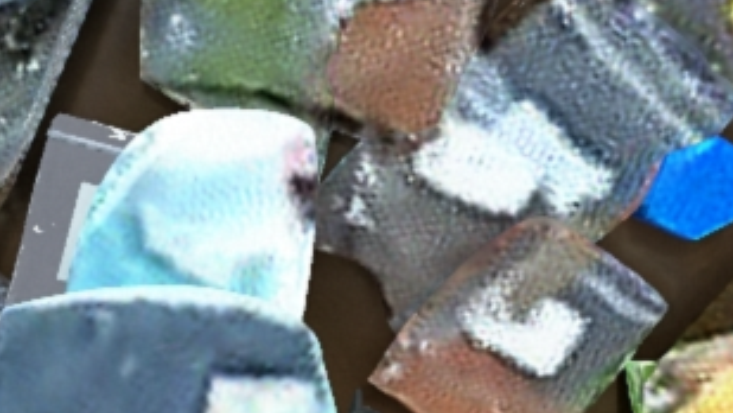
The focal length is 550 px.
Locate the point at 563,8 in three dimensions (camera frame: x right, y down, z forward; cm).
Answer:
(4.2, -4.9, 17.0)

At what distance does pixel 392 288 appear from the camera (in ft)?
0.52

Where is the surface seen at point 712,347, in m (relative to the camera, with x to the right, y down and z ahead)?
(0.078, 0.037, 0.182)

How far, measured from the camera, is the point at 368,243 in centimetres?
15.6

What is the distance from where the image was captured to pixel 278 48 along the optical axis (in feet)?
0.46

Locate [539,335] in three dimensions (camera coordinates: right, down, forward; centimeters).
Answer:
(3.8, 3.4, 16.8)

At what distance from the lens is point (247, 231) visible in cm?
13.8

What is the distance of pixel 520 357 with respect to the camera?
0.17 meters

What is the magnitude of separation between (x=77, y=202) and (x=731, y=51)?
17.2 cm

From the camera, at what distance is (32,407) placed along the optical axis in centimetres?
7.7

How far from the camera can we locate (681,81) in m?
0.18

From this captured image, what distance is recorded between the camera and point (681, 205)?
0.606 feet

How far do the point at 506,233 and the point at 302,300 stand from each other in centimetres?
5.5

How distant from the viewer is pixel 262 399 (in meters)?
0.09

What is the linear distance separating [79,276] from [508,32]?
12.6 centimetres
